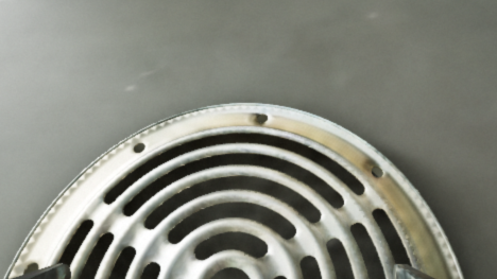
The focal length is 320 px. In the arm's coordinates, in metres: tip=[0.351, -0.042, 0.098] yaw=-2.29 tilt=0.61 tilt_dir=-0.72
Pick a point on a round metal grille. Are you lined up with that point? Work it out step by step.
Round metal grille: at (346, 151)
Going straight down, the gripper lands at: (237, 264)
Error right in the picture ≈ 0.039 m
Error up in the picture ≈ 0.042 m
Picture right, in the arm's axes = (cos(yaw), sin(yaw)) = (cos(-2.29), sin(-2.29)) = (-0.659, -0.752)
Picture up, in the arm's axes = (-sin(yaw), cos(yaw)) = (0.752, -0.659)
Move = error right × picture right + error up × picture up = 0.039 × (-0.659, -0.752) + 0.042 × (0.752, -0.659) = (0.006, -0.057) m
Goal = tip + move = (0.351, -0.042) + (0.006, -0.057) = (0.357, -0.099) m
Length of the move = √(0.006² + (-0.057)²) = 0.057 m
Lined up (within 0.02 m)? 0.057 ≥ 0.02, so no
